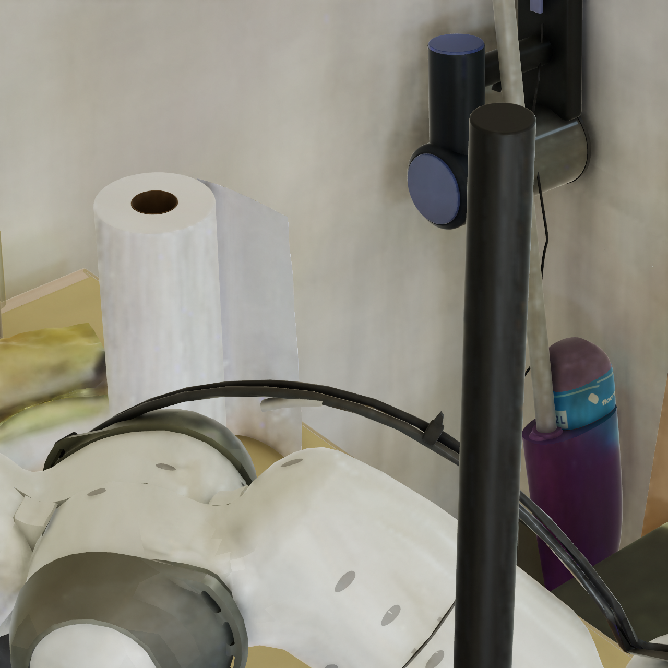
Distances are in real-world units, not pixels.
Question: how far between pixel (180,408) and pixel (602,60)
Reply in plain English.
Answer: Between pixel (180,408) and pixel (602,60), the distance is 3 ft.

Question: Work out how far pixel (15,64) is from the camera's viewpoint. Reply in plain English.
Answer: The distance from the camera to pixel (15,64) is 9 ft.

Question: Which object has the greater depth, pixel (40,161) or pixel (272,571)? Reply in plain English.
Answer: Of pixel (40,161) and pixel (272,571), the one farther from the camera is pixel (40,161).

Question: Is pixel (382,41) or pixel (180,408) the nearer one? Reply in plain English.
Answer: Measured from the camera, the closer of pixel (382,41) and pixel (180,408) is pixel (180,408).

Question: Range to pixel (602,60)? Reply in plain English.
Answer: The distance between the lens and pixel (602,60) is 10 ft.

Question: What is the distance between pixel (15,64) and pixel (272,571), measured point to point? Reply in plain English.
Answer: From pixel (15,64) to pixel (272,571) it is 4 ft.

